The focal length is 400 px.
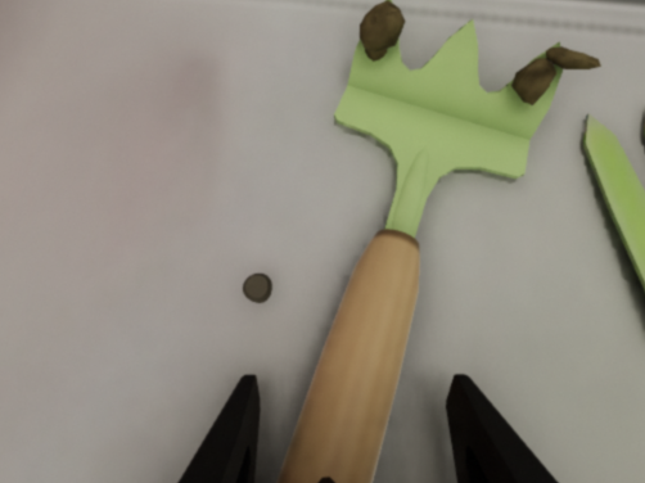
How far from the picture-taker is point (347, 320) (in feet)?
0.358

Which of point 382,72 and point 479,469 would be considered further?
point 382,72

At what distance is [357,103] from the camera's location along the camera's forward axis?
0.149 m

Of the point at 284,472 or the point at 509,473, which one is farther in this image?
the point at 284,472

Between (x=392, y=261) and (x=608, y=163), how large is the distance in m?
0.092

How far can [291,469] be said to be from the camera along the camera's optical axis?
9.6 centimetres

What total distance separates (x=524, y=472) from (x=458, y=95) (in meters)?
0.117

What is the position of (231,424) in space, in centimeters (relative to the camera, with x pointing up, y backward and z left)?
(-3.7, -8.5, 1.8)

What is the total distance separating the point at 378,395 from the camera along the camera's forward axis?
101 millimetres

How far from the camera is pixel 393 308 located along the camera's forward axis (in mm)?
109

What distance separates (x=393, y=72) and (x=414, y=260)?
0.235ft

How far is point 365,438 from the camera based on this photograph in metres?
0.097

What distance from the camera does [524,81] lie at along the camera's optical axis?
5.01 inches

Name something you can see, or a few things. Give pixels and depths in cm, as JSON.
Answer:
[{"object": "green hand rake", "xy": [356, 391], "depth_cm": 10.0}]

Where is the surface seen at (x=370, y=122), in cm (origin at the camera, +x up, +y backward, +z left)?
(4.4, -14.6, -1.8)

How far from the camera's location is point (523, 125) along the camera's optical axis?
0.467ft
